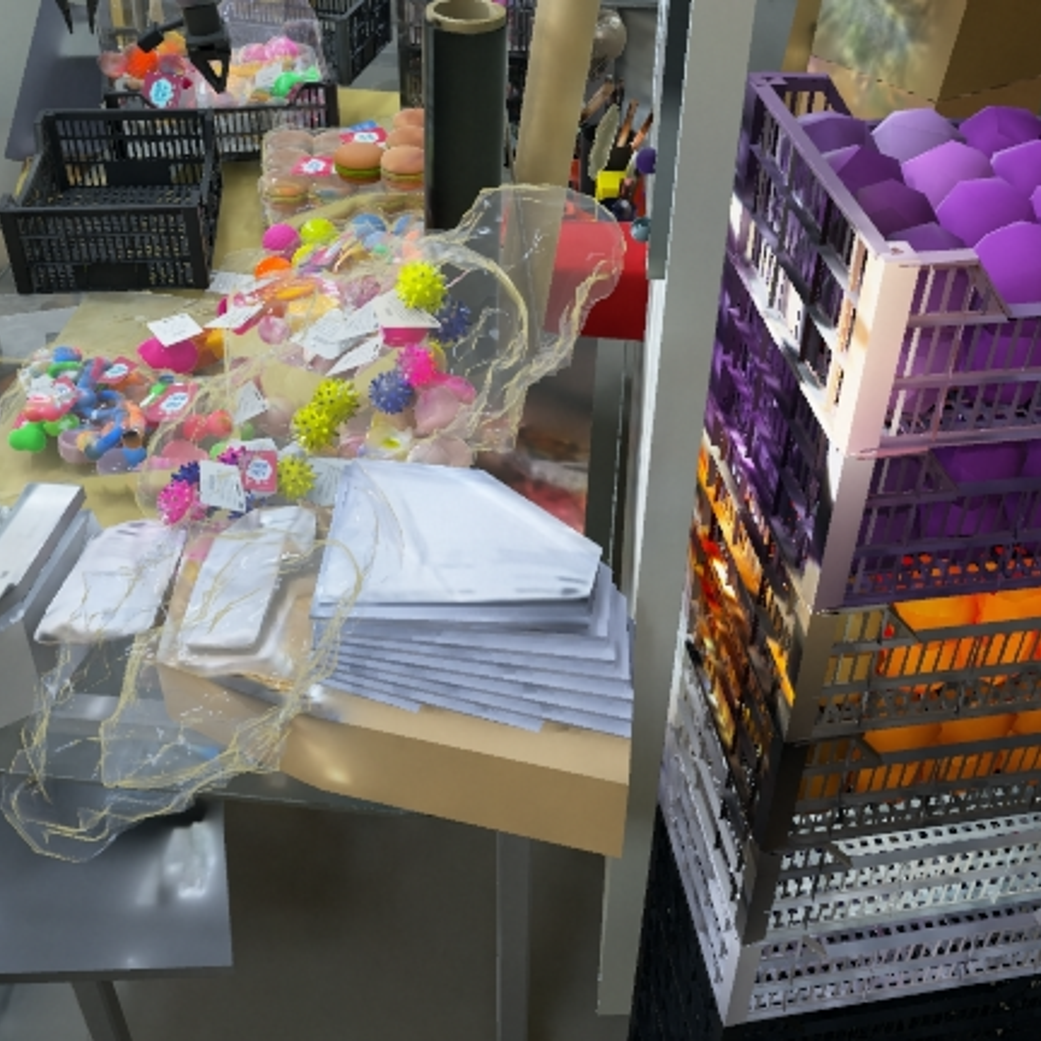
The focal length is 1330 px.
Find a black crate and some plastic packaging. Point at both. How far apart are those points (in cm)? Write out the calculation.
Black crate: pixel (237, 155), depth: about 235.4 cm
Plastic packaging: pixel (244, 620), depth: about 112.6 cm
Gap across the image: about 81.6 cm
Depth gap = 235.4 - 112.6 = 122.8 cm
Distance = sqrt(gap across the image^2 + depth gap^2) = sqrt(81.6^2 + 122.8^2) = 147.4 cm
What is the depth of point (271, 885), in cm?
213.6
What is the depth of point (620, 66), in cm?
226.0
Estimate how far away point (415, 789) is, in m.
1.294
